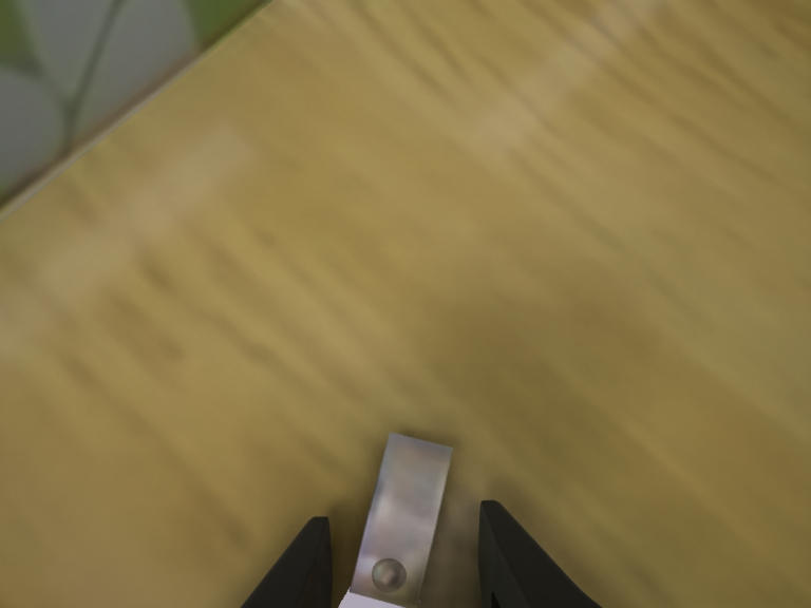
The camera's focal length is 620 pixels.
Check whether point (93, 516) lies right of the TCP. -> nope
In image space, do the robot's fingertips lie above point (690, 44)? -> nope
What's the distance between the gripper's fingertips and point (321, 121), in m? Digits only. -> 0.098
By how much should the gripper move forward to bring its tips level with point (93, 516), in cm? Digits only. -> 0.9
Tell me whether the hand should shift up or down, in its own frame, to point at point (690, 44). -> up
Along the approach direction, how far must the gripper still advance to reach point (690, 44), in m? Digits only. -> 0.090
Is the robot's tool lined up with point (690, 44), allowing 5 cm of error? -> nope
